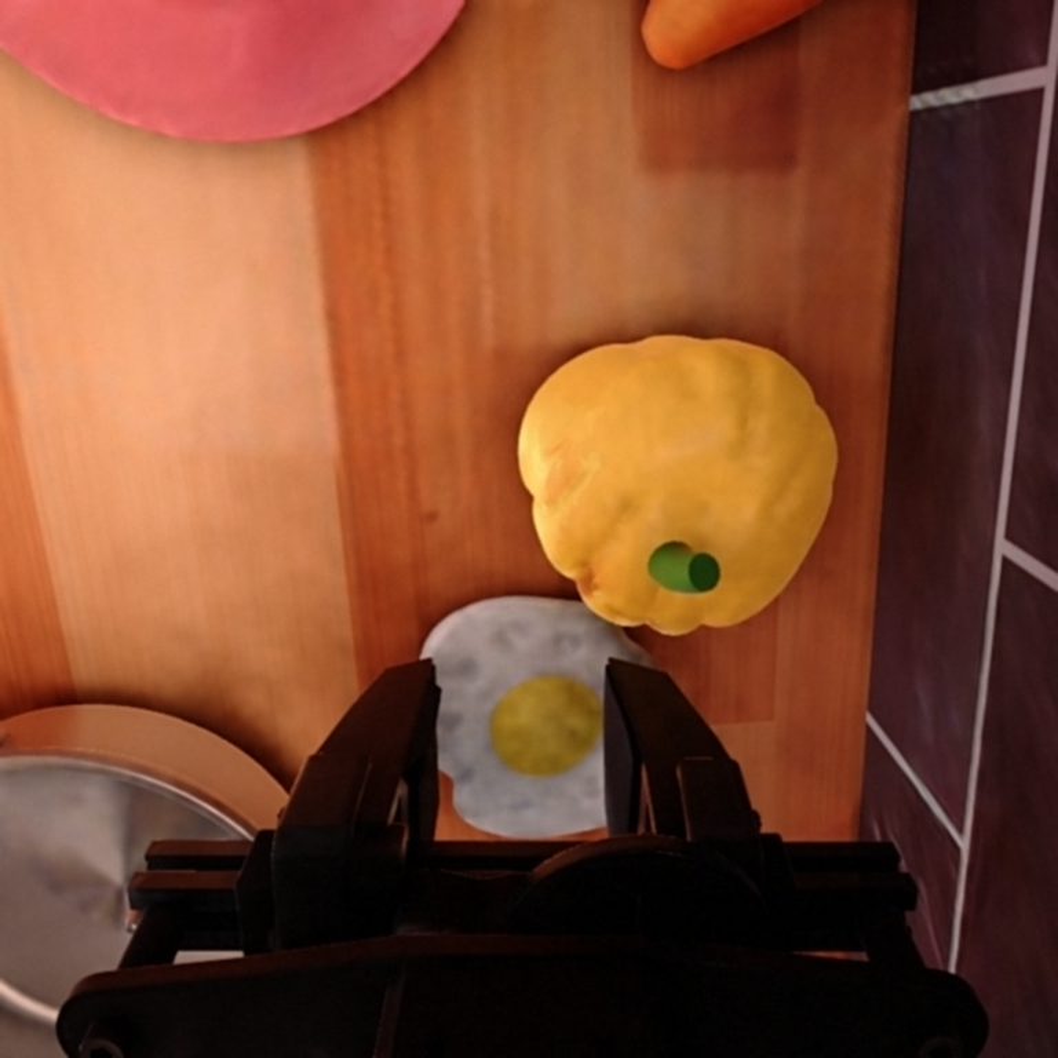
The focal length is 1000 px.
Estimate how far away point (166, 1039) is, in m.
0.111
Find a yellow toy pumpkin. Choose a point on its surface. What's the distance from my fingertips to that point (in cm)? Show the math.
Where the fingertips would meet: at (522, 731), depth ≈ 16.9 cm
Yellow toy pumpkin: at (689, 433), depth ≈ 15.3 cm
Ahead = object depth − fingertip depth = 15.3 − 16.9 = -1.6 cm
Right of the fingertips ≈ 2.6 cm
Down from the fingertips ≈ -4.9 cm
Straight-line distance = √(ahead² + right² + down²) = √((-1.6)² + 2.6² + (-4.9)²) = 5.8 cm
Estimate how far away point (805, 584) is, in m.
0.208
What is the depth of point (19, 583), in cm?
19.8
